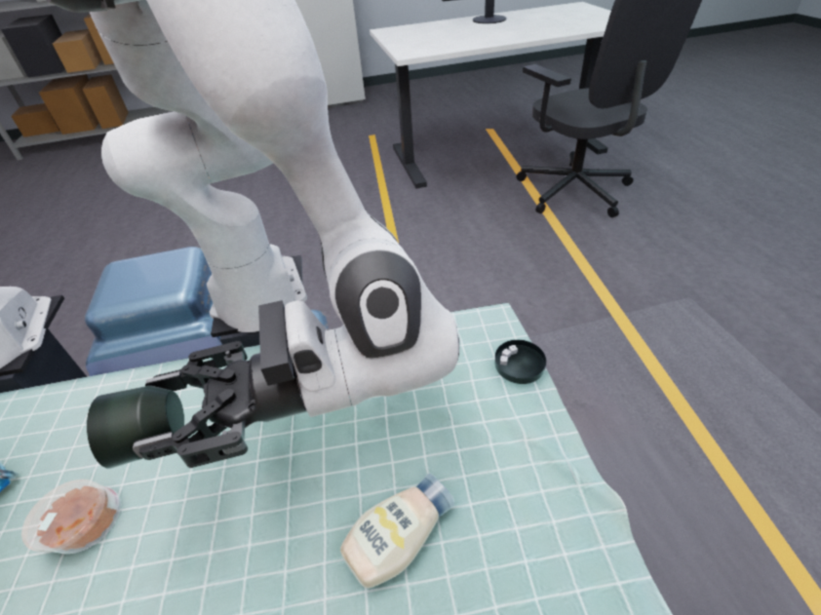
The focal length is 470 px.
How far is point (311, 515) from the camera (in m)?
0.614
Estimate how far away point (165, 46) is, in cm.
53.0
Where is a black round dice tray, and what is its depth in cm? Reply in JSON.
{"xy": [527, 366], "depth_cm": 77.1}
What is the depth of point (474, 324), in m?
0.858
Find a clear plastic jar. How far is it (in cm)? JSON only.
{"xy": [103, 528], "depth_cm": 60.2}
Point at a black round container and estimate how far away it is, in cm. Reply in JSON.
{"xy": [151, 411], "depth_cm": 47.2}
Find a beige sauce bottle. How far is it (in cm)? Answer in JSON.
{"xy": [390, 530], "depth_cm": 55.5}
